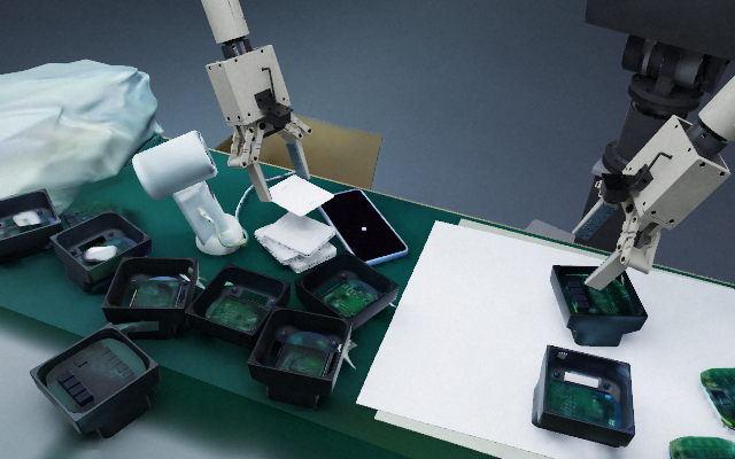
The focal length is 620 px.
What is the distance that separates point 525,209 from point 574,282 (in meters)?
1.60

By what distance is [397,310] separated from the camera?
0.78 meters

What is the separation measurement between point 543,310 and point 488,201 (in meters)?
1.59

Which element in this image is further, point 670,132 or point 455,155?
point 455,155

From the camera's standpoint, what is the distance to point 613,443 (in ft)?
1.99

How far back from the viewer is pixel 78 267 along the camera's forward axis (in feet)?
2.48

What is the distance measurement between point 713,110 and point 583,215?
2.343ft

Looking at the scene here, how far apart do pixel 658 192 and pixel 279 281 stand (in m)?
0.42

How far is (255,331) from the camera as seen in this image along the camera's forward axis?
2.208ft

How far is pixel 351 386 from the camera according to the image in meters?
0.68

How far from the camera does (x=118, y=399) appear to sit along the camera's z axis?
23.92 inches

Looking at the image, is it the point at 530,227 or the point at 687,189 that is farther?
the point at 530,227

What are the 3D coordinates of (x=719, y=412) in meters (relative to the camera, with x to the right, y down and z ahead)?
(0.375, 0.195, 0.661)

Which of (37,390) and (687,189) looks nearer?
(687,189)

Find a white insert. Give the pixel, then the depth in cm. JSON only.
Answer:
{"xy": [300, 189], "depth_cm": 85.3}

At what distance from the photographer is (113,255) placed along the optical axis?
78.9cm

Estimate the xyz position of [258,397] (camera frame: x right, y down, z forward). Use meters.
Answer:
(-0.117, 0.181, 0.667)

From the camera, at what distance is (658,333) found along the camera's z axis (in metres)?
0.77

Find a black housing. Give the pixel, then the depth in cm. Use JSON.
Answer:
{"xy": [587, 418], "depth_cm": 63.6}
